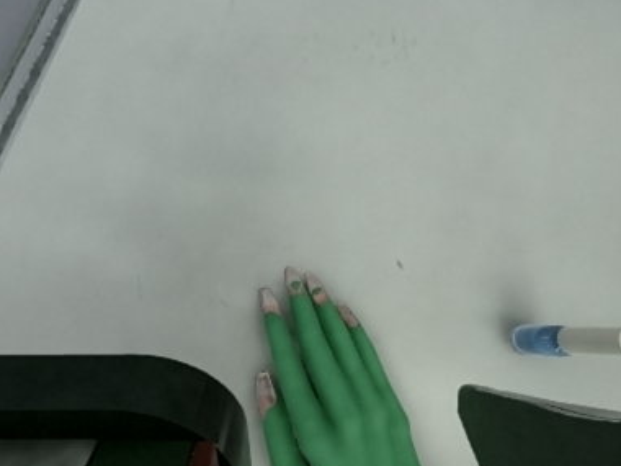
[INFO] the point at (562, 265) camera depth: 31.5cm
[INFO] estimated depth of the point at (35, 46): 31.6cm
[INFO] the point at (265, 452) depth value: 25.5cm
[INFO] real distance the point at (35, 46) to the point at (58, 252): 18.2cm
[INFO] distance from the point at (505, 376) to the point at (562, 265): 10.3cm
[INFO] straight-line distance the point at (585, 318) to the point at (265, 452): 25.8cm
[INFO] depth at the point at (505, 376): 28.7cm
